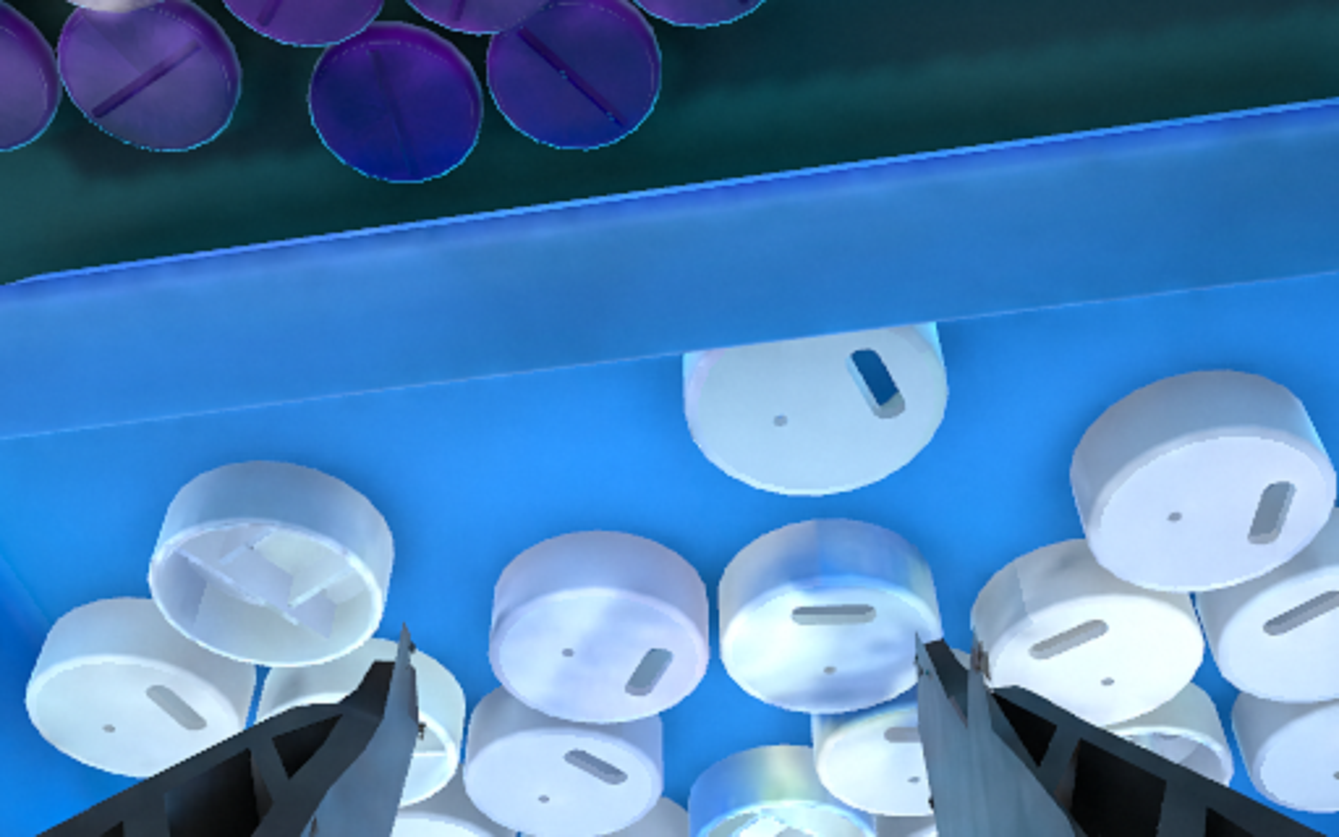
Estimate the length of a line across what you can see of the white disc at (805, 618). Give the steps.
True size ≈ 2.2 cm
Opposite edges: (719, 629), (935, 602)
Size in pixels = √((935 − 719)² + (629 − 602)²) = 218 px
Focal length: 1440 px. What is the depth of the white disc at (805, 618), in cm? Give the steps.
Depth = focal length × true size / size in pixels = 1440 × 2.2 / 218 = 14.5 cm
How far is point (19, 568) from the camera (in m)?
0.15
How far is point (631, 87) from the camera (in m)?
0.11
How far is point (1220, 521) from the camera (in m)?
0.14
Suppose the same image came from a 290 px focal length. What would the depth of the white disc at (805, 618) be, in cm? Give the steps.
Depth = focal length × true size / size in pixels = 290 × 2.2 / 218 = 2.9 cm
